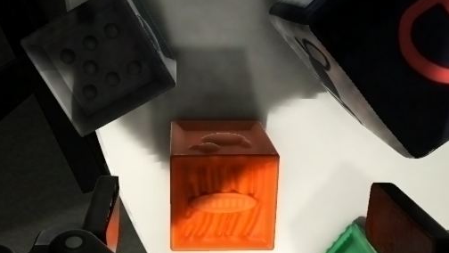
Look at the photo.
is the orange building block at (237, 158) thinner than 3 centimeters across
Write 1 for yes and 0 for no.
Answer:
0
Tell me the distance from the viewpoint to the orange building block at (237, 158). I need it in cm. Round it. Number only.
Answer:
22
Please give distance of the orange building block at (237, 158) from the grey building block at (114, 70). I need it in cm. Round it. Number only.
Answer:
7
